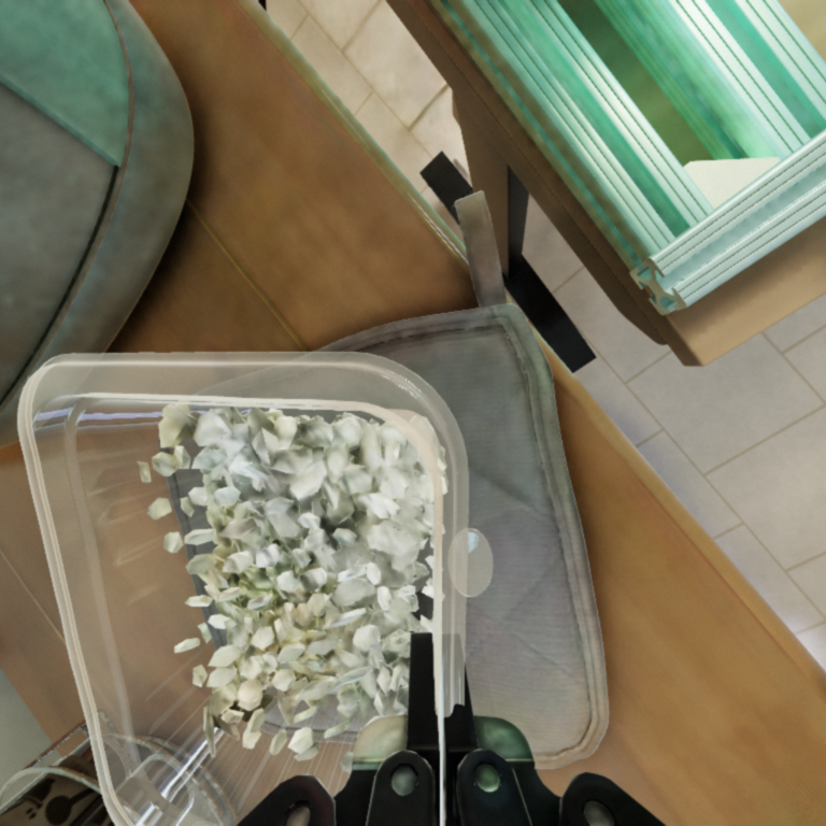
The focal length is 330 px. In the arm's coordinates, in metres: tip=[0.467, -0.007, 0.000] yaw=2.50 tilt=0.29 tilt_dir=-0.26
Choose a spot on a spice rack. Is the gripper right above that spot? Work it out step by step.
Spice rack: at (50, 769)
Spot straight below the gripper: (457, 579)
Error right in the picture ≈ -0.230 m
Error up in the picture ≈ -0.135 m
Picture right, in the arm's axes = (cos(yaw), sin(yaw)) = (cos(2.50), sin(2.50)) = (-0.801, 0.598)
Picture up, in the arm's axes = (-sin(yaw), cos(yaw)) = (-0.598, -0.801)
Move = error right * picture right + error up * picture up = -0.230 * (-0.801, 0.598) + (-0.135) * (-0.598, -0.801) = (0.265, -0.029) m
New position = tip + move = (0.467, -0.007) + (0.265, -0.029) = (0.732, -0.036) m
Distance to move = sqrt(0.265^2 + (-0.029)^2) = 0.267 m
Lined up (within 0.02 m)? 0.267 >= 0.02, so no
